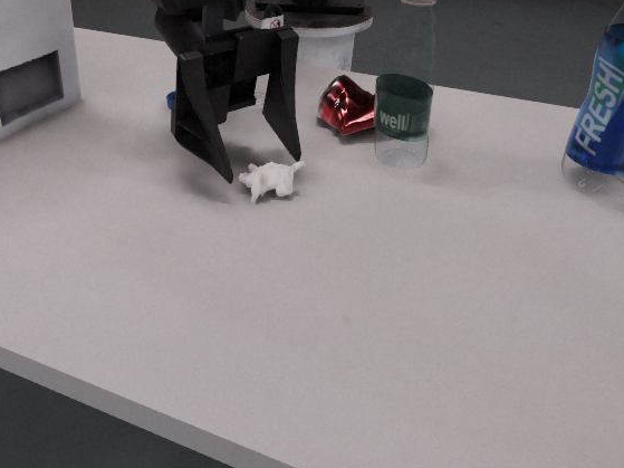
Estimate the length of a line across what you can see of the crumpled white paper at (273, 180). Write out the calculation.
Physical span ≈ 3.3 cm
Opposite edges: (269, 163), (278, 196)
Apparent span = √((278 - 269)² + (196 - 163)²) = 34 px
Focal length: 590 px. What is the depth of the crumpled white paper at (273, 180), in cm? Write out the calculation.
Depth = focal length × physical span / apparent span = 590 × 3.3 / 34 = 57.3 cm
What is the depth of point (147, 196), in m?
0.565
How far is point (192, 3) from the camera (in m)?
0.523
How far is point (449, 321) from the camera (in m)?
0.428
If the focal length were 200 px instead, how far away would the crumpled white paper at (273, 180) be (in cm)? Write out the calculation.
Depth = focal length × physical span / apparent span = 200 × 3.3 / 34 = 19.4 cm
